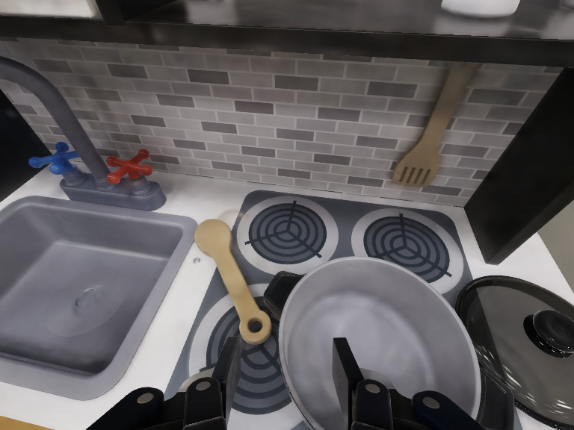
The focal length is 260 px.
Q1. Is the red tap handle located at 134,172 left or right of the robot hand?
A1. It's left for the red tap handle located at 134,172.

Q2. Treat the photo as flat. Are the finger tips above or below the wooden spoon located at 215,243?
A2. In the photo, the finger tips are below the wooden spoon located at 215,243.

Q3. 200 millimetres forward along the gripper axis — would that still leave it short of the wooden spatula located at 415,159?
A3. no

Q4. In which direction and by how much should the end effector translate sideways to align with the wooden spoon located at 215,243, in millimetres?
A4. It's 77 millimetres left.

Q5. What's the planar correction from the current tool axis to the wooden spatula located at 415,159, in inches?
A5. Aligning the claw with the wooden spatula located at 415,159 in the end effector's frame takes 5.5 inches right and 5.3 inches up.

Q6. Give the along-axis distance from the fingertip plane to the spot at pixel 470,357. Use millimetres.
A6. Around 18 millimetres forward.

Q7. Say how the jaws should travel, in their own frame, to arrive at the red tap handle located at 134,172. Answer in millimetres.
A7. The TCP reaches the red tap handle located at 134,172 after a tool-frame translation of 175 millimetres left, 124 millimetres up and 157 millimetres forward.

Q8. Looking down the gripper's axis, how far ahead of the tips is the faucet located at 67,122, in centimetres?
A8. 11.7 centimetres from the fingertips.

